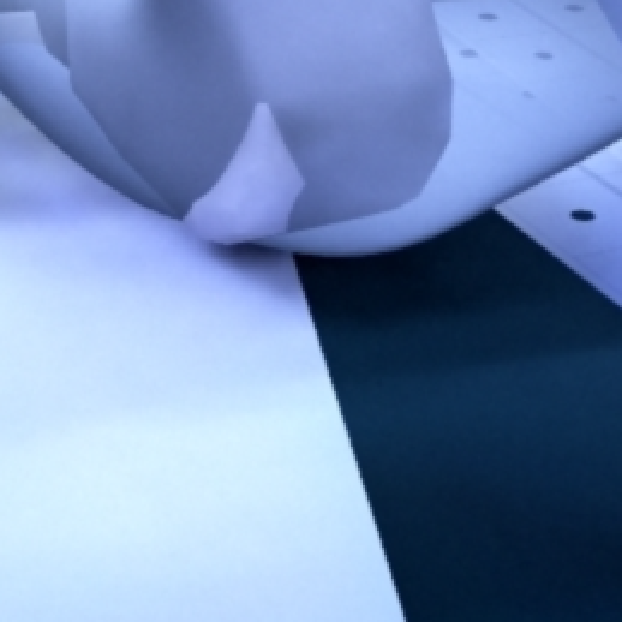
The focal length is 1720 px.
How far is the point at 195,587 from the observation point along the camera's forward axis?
15.10 inches

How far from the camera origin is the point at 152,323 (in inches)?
19.16

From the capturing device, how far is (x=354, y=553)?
0.396m

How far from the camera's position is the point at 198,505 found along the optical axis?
0.410 metres

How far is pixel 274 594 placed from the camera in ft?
1.254

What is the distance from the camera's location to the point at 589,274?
519 millimetres

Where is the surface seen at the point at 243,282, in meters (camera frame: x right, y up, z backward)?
(-0.020, 0.008, -0.509)

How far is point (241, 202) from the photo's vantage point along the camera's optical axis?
0.487 meters

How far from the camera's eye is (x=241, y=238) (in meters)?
0.511

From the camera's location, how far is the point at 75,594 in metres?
0.380
